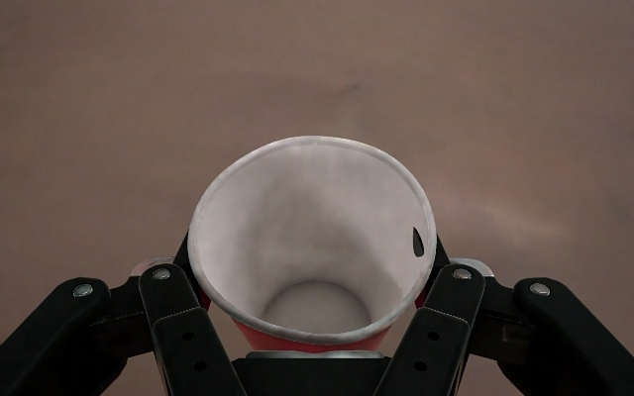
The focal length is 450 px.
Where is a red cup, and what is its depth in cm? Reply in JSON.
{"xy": [302, 261], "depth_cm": 20.4}
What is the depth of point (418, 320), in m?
0.097
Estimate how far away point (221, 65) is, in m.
0.408
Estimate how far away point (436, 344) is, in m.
0.091
